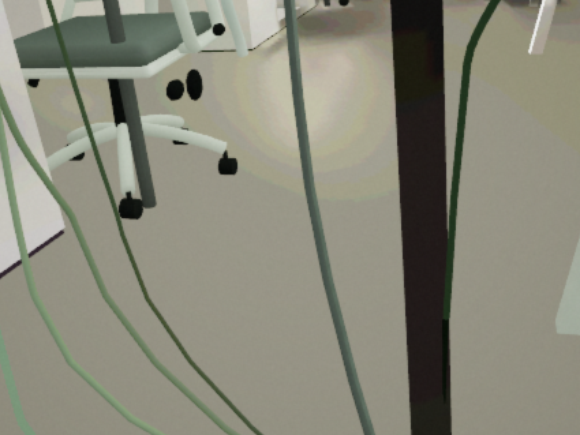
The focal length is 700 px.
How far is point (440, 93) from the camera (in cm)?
50.0
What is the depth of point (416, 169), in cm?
51.7
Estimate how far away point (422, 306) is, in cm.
56.2
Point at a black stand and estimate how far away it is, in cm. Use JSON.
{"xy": [426, 281], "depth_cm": 55.2}
